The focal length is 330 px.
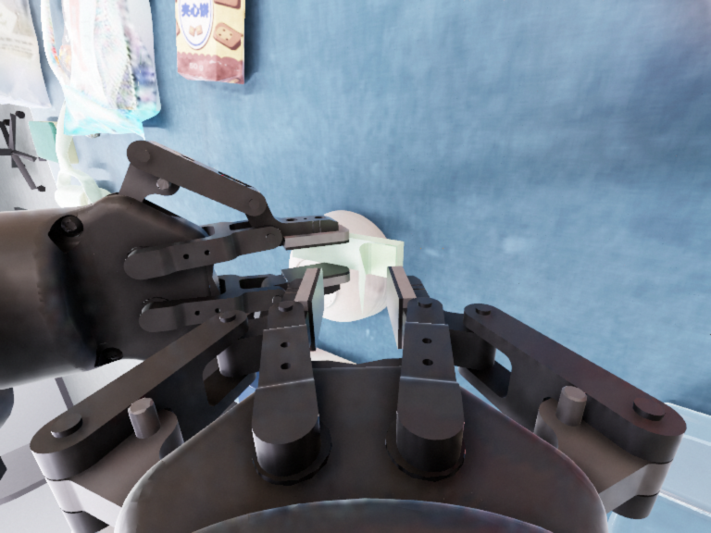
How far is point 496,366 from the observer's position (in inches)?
4.50

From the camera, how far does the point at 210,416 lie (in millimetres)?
99

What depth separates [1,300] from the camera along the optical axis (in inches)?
4.60

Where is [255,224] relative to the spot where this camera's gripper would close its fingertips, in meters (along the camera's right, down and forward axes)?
(-0.051, -0.033, 0.013)

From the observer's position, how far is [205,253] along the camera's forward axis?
15.8cm

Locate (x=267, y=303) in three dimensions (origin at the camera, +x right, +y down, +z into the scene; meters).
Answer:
(-0.048, 0.020, 0.180)

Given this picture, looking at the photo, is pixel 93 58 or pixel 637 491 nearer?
pixel 637 491

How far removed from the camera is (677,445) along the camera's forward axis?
0.065m

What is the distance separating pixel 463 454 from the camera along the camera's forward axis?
0.061 m

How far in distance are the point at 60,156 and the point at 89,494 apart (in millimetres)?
684

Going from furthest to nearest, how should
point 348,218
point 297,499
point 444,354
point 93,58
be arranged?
point 93,58 > point 348,218 > point 444,354 > point 297,499

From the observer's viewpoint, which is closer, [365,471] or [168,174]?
[365,471]

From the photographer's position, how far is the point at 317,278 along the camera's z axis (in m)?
0.143

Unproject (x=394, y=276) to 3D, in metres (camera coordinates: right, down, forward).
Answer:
(0.017, 0.004, 0.143)

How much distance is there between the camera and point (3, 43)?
1.736 feet

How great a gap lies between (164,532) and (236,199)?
0.431 feet

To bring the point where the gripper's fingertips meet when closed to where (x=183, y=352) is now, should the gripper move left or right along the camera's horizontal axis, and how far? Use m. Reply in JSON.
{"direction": "left", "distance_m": 0.048}

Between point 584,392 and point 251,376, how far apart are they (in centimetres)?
9.7

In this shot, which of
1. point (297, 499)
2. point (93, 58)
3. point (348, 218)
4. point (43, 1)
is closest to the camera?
point (297, 499)

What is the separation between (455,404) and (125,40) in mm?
509

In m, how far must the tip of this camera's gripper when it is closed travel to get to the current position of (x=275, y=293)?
0.050

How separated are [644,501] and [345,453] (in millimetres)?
65

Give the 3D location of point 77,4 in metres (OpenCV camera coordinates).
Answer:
(-0.317, -0.299, 0.382)

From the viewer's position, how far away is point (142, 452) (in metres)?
0.072

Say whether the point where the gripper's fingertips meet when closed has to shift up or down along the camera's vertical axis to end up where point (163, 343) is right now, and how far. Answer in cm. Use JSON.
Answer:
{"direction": "down", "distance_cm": 2.7}

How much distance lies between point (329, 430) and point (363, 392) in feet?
0.045

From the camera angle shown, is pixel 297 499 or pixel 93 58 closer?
pixel 297 499
